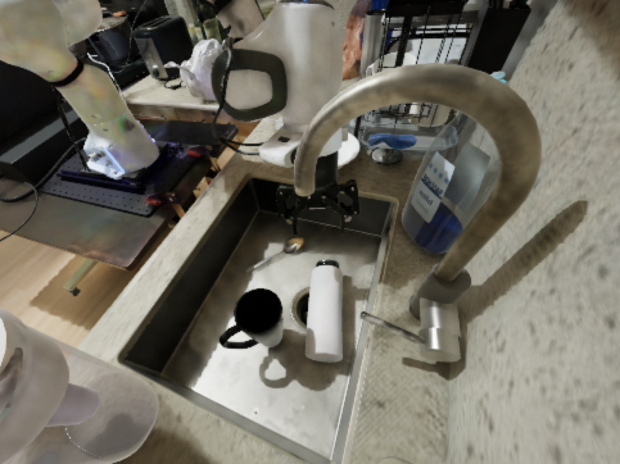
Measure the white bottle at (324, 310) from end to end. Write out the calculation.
True span: about 22.5 cm
Endpoints: (324, 259), (324, 361)
Span in the image = 361 - 259 = 102 px
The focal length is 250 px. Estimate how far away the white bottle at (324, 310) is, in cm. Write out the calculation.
Depth = focal length * true span / span in the image = 250 * 22.5 / 102 = 55.1 cm
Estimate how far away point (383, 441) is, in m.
0.33
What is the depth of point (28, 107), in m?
0.88
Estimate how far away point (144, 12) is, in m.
1.29
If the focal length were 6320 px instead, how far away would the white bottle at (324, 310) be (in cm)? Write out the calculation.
Depth = focal length * true span / span in the image = 6320 * 22.5 / 102 = 1394.1 cm
